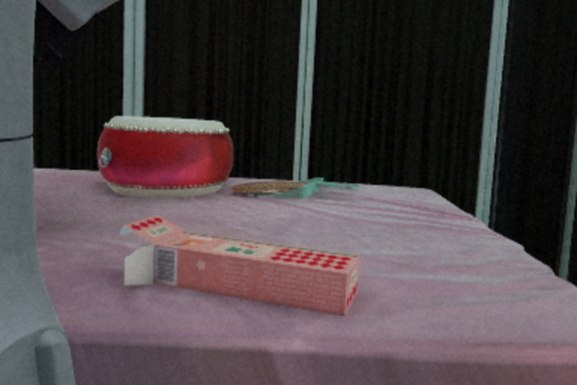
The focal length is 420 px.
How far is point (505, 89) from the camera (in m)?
1.259
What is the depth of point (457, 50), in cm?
125.9
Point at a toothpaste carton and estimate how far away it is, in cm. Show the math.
Location: (259, 266)
Opposite edges: (136, 249), (357, 280)
Span in the image = √((357 - 136)² + (280 - 249)²) = 223 px
Real span ≈ 19.4 cm
Distance from the camera = focal length × real span / span in the image = 420 × 19.4 / 223 = 36.5 cm
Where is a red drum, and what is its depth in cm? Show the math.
Location: (126, 143)
Opposite edges: (163, 198), (166, 117)
Span in the image = √((166 - 163)² + (198 - 117)²) = 81 px
Real span ≈ 13.8 cm
Distance from the camera = focal length × real span / span in the image = 420 × 13.8 / 81 = 71.6 cm
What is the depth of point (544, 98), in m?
1.419
